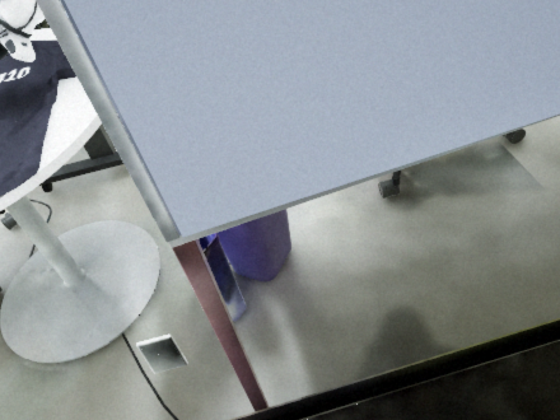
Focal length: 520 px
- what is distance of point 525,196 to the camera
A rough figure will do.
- I'd say 1.7 metres.
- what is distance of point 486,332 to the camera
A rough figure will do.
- I'd say 1.4 metres.
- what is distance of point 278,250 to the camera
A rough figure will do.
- I'd say 1.6 metres.
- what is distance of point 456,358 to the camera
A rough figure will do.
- I'd say 1.3 metres.
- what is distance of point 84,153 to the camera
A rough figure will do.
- I'd say 2.4 metres.
